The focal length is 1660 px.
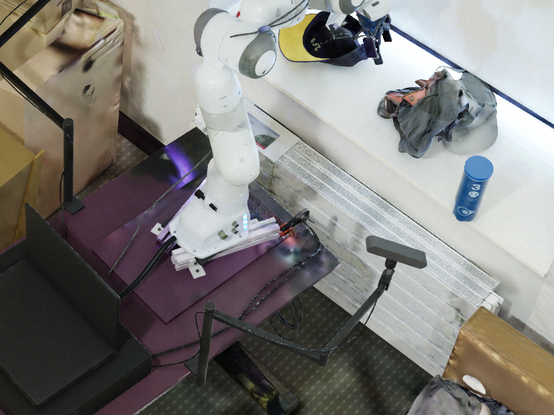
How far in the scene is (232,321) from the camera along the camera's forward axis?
3996 millimetres

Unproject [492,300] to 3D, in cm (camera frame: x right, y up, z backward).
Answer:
(60.1, -25.9, -463.4)

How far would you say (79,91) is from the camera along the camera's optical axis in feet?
16.42

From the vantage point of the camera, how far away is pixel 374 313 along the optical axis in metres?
4.98

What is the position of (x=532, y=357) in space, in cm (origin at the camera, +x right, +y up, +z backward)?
(68.3, -40.2, -443.6)

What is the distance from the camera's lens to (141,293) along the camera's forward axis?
435.5 cm

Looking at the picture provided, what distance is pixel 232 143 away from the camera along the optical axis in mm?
4130

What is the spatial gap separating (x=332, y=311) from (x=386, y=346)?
207 mm

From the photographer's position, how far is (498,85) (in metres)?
4.78

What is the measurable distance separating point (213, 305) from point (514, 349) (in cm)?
91.9

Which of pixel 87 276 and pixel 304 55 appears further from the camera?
pixel 304 55

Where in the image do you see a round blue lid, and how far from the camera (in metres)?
(476, 168), 4.410 metres

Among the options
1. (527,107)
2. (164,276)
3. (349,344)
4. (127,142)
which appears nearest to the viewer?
(164,276)

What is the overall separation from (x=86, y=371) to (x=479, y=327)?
108.5cm

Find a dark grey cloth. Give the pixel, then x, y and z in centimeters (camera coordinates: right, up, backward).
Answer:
(421, 105), at (39.2, 27.7, -450.4)

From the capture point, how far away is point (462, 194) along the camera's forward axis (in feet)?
14.67

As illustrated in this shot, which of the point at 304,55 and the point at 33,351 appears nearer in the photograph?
the point at 33,351

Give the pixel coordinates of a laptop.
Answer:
[54,343]

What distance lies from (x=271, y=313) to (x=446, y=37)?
1.01 meters

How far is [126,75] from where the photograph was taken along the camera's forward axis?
17.554 feet
